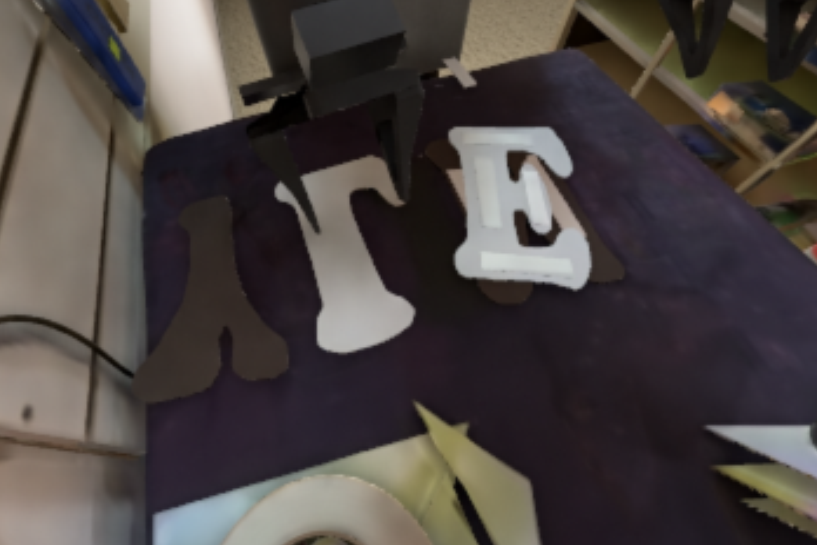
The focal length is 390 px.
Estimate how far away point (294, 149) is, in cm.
42.3
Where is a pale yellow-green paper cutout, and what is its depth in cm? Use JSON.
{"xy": [491, 482], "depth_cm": 25.0}
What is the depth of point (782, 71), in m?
0.280
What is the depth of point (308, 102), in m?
0.232
